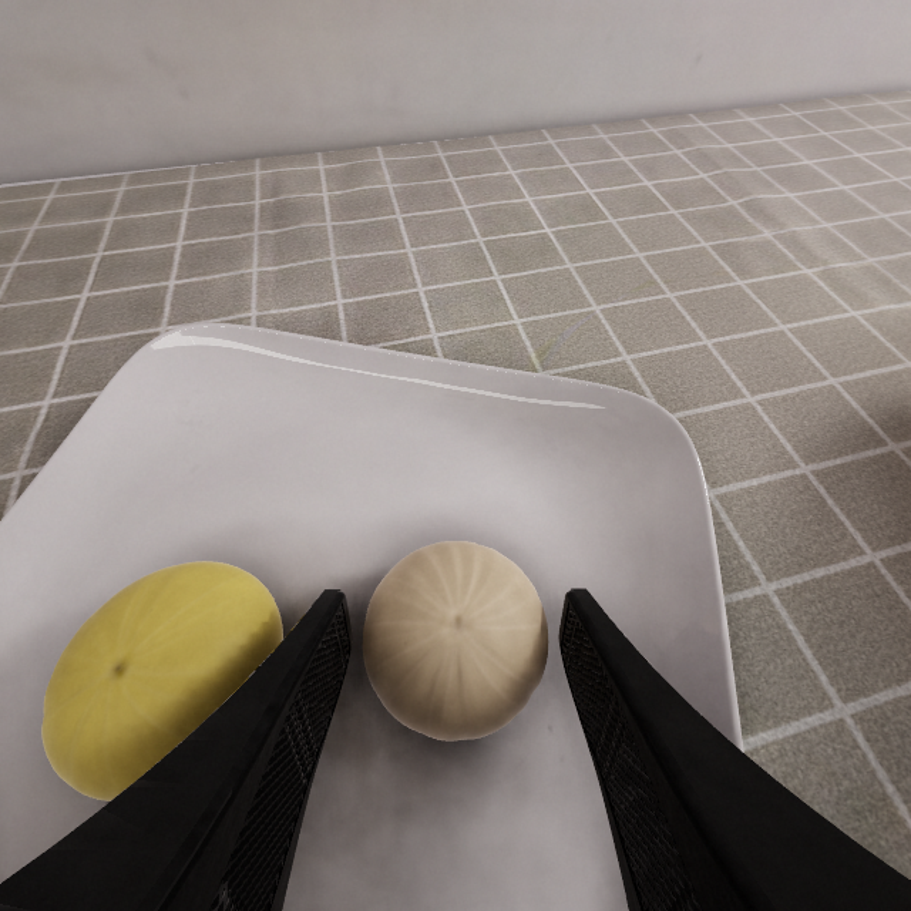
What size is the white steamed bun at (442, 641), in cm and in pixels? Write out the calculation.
Physical size ≈ 4.8 cm
Opposite edges: (363, 641), (548, 641)
Size in pixels = 548 - 363 = 185 px
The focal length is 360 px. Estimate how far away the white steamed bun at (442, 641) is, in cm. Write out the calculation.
Depth = focal length · physical size / size in pixels = 360 · 4.8 / 185 = 9.3 cm
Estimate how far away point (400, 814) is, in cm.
9.9
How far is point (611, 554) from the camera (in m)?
0.131
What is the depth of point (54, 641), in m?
0.118
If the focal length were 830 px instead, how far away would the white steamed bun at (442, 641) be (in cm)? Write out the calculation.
Depth = focal length · physical size / size in pixels = 830 · 4.8 / 185 = 21.5 cm
